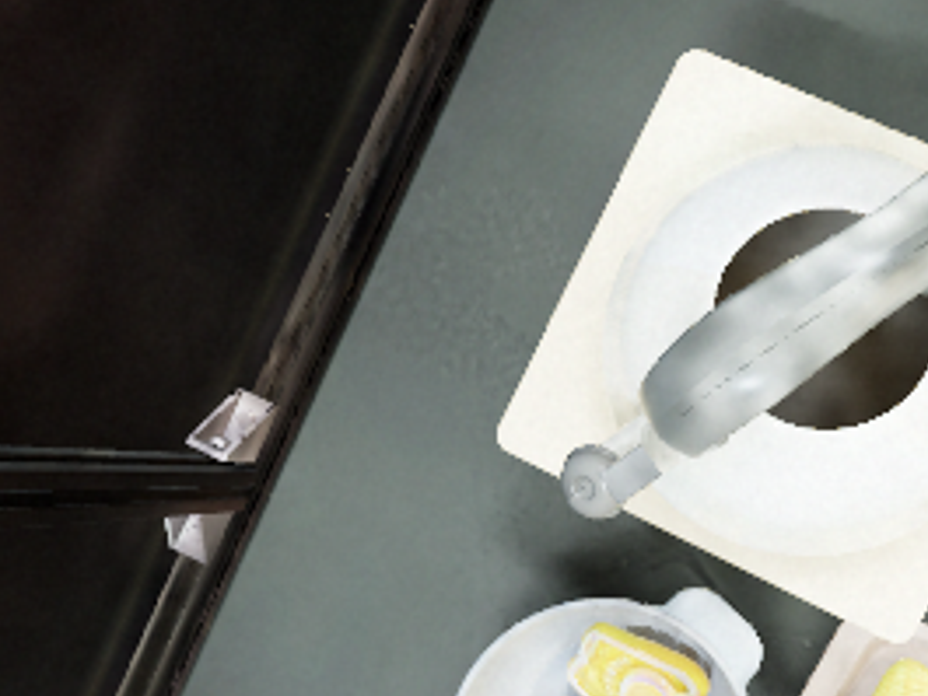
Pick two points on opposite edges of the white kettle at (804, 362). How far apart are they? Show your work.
Physical size ≈ 11.7 cm
Endpoints: (767, 552), (848, 143)
Size in pixels = √((848 - 767)² + (552 - 143)²) = 417 px
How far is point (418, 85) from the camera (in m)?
0.441
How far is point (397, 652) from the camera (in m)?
0.452
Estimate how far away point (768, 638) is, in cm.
42.6
